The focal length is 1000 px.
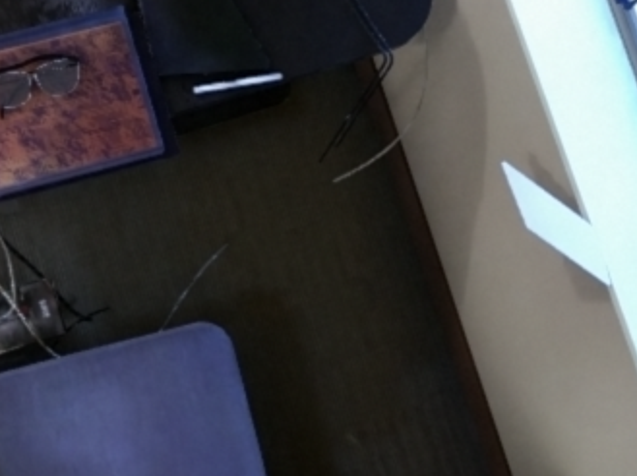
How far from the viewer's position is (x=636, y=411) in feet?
4.600

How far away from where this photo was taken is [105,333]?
197.2cm

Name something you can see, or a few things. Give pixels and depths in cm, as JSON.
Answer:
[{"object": "flat black rectangle", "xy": [184, 0], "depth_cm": 133.7}, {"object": "reddish-brown box", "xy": [4, 148], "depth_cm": 122.6}, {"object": "glasses", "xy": [4, 84], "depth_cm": 121.9}]

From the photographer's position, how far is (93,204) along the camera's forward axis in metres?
2.006

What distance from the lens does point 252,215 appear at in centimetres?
205.9

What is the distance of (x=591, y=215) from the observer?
1.334 m

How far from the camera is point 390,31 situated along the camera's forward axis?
1391mm

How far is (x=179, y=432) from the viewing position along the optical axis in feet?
5.058

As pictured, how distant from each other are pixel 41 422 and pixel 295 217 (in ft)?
2.470

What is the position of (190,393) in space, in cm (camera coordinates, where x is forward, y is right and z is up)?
(155.5, -20.1, -24.5)

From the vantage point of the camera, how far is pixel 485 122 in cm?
160.8

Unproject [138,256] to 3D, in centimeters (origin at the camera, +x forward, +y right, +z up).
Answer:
(200.6, -36.6, -3.8)
